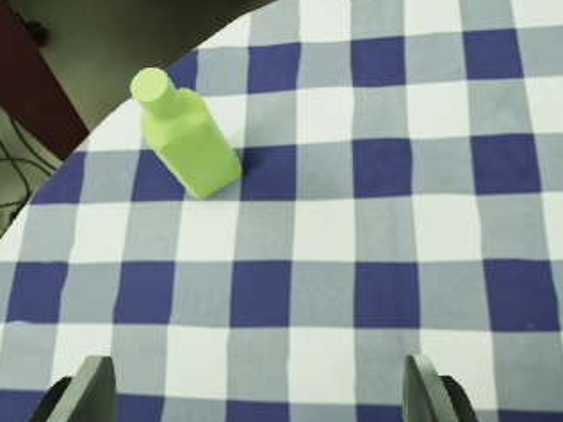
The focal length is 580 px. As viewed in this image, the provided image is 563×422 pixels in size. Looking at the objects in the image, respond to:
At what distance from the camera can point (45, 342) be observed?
0.398 m

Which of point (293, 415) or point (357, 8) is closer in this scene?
point (293, 415)

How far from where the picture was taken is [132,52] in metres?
1.418

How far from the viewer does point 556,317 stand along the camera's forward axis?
0.348m

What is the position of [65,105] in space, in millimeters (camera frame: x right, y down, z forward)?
(-397, -193, 1062)

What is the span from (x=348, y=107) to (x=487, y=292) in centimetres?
15.8

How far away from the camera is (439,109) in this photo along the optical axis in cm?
40.7

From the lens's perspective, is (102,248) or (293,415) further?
(102,248)

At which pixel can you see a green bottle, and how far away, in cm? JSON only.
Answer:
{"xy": [205, 152], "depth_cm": 36.7}

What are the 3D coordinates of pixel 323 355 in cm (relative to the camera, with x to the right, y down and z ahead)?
(2.6, 8.8, 36.4)

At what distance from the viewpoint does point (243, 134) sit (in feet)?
1.401

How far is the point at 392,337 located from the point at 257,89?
0.671 feet

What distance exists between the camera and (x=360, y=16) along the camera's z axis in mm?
445

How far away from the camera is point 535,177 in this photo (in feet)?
1.242

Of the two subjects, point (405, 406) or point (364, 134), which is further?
point (364, 134)

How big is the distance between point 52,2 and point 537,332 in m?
1.534

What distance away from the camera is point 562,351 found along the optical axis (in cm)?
34.2

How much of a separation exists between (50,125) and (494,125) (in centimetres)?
89.6
